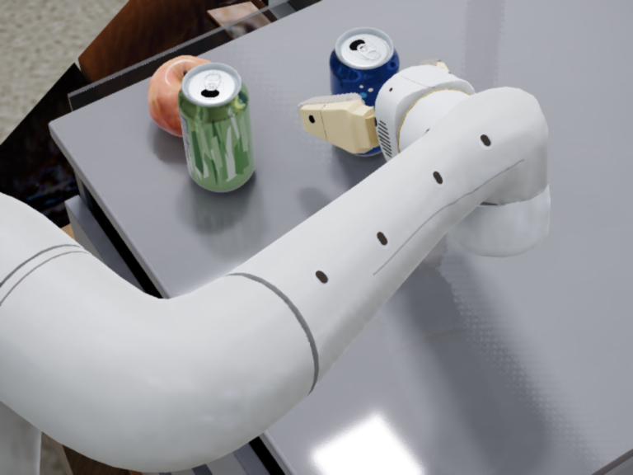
[request] Which one is closer to the lens, the green soda can seen at (214, 102) or the spot at pixel (41, 31), in this image?
[reply] The green soda can seen at (214, 102)
[request] Say the depth of the spot at pixel (11, 105).
[reply] 2.52 metres
[request] Need to know if the spot at pixel (396, 107) is further from the camera than the spot at pixel (417, 47). Reply YES or NO.
[reply] NO
[request] How far does the camera sit from the spot at pixel (503, 95)?
[reply] 0.94 metres
[request] Please report the distance between the lens and the spot at pixel (0, 156).
[reply] 1.82 metres
[request] From the green soda can seen at (214, 102), how far is the spot at pixel (503, 95)?
[reply] 0.31 metres
